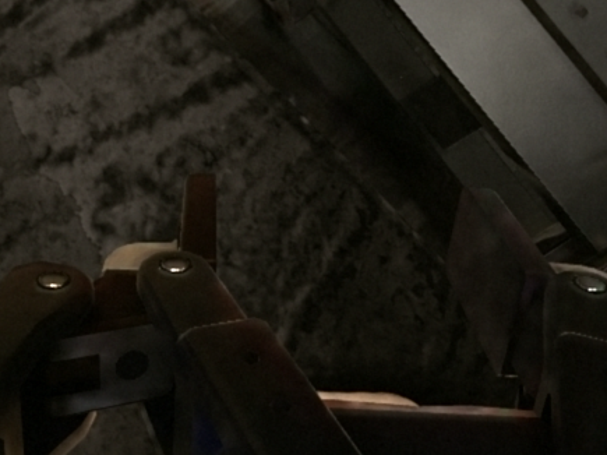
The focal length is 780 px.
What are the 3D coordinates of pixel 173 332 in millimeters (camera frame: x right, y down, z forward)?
(-18, 14, 106)

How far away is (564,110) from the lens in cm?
37.4

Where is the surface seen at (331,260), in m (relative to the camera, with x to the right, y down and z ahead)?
(0.013, 0.016, 0.398)

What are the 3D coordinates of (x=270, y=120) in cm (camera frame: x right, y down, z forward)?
(-1.8, -5.4, 39.6)

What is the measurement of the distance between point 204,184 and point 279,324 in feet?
0.820

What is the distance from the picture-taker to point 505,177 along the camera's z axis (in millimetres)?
1188

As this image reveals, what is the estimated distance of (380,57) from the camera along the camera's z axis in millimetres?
1189

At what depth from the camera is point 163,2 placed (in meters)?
0.398

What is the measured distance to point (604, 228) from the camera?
374mm

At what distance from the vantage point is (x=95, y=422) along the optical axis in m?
0.399

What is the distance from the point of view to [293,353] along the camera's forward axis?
398 mm

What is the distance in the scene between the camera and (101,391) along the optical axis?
0.119 metres

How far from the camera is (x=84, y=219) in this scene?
0.395 meters
